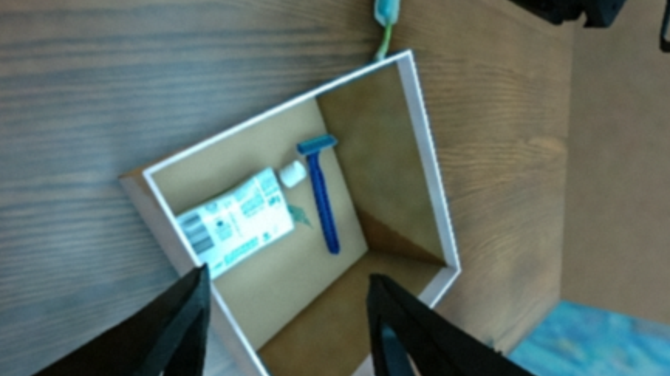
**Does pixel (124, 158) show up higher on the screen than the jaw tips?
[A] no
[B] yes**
B

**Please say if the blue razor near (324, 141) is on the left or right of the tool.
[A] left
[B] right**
B

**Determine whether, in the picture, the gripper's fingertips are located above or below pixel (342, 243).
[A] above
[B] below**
B

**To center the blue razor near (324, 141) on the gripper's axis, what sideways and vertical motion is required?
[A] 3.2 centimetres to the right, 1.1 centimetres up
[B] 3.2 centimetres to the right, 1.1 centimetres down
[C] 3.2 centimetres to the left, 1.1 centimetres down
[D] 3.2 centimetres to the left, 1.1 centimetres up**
B

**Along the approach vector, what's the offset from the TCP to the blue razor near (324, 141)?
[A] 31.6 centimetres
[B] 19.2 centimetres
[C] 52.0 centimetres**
B

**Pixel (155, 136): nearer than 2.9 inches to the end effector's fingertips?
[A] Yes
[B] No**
B

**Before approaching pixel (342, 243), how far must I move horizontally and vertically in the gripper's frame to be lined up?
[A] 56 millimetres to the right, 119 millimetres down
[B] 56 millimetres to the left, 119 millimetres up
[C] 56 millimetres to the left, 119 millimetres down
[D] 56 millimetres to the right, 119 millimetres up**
A

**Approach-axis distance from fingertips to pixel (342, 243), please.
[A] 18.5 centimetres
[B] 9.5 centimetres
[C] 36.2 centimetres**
A

